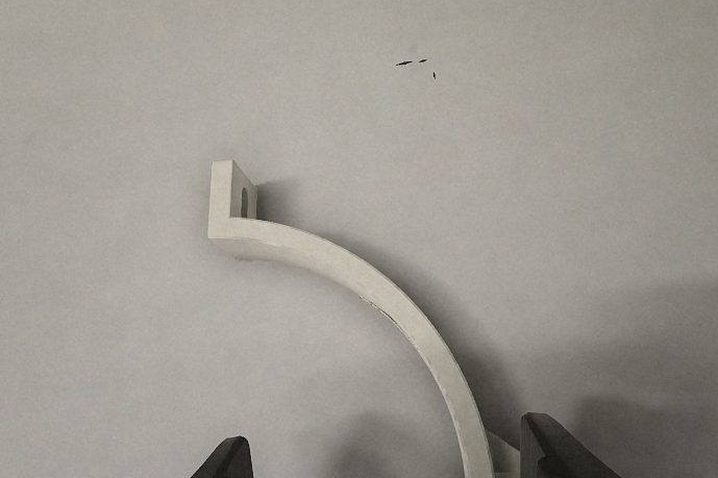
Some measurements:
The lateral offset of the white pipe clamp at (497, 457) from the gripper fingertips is 2.1 cm right.
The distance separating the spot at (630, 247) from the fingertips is 7.7 cm.
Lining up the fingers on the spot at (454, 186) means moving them 1.7 cm right and 4.0 cm up.
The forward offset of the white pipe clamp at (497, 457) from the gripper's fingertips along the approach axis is 0.9 cm.
